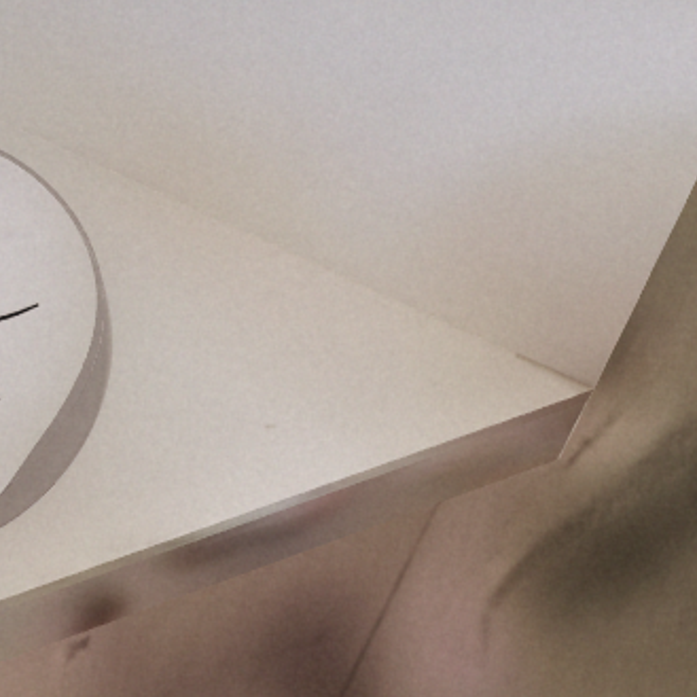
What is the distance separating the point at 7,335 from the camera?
2.670 feet

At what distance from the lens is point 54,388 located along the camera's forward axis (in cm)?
83.5

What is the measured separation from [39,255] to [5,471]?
101mm

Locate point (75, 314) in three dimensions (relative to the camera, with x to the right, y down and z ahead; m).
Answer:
(-0.128, -0.016, 0.847)

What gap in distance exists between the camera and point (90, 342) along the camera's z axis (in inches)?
33.68

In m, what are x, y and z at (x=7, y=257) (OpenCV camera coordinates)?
(-0.156, -0.042, 0.821)

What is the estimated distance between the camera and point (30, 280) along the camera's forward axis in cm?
82.7

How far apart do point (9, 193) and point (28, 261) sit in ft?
0.123

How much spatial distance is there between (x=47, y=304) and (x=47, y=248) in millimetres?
28

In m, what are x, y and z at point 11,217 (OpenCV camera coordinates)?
(-0.156, -0.061, 0.834)

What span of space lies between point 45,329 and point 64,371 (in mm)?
23

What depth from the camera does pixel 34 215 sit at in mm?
848

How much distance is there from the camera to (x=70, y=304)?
84.6 centimetres

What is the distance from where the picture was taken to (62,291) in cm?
84.2

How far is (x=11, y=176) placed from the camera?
0.858 metres

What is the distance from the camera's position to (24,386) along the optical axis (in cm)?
82.2

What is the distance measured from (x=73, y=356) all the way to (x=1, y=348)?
42 millimetres
